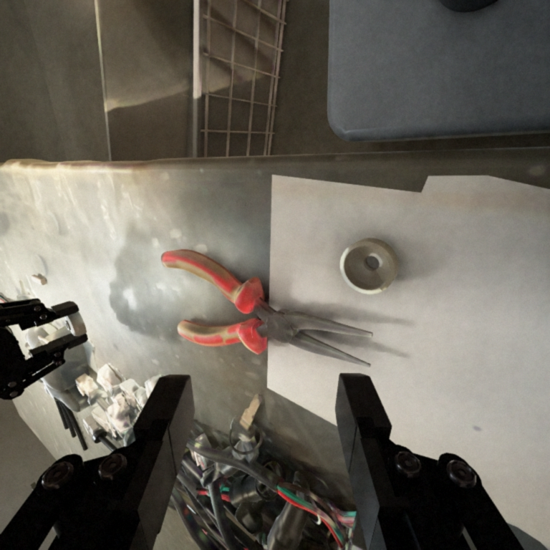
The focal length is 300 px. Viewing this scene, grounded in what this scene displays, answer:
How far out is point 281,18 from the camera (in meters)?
0.83

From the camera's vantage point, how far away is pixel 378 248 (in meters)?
0.12

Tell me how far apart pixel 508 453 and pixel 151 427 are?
0.15 meters

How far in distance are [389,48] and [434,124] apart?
150 millimetres

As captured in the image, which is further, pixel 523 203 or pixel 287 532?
pixel 287 532

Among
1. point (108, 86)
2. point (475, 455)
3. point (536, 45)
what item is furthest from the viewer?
point (108, 86)

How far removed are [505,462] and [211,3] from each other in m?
0.88

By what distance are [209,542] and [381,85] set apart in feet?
2.21

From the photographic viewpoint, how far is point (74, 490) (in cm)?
5.8

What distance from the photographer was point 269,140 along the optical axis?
0.98m

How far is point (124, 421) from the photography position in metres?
0.33

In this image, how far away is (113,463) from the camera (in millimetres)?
60

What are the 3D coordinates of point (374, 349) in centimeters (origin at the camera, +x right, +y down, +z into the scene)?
(5.2, 3.9, 15.5)

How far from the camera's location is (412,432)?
0.16 metres

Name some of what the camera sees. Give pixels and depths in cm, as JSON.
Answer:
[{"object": "red handled pliers", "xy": [288, 322], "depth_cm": 16.6}, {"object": "thick round ring", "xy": [363, 281], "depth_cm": 14.0}]

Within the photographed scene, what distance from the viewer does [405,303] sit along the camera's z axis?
13.8 cm

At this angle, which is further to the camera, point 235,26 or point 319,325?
point 235,26

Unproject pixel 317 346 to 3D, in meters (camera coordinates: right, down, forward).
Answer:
(0.023, 0.039, 0.161)
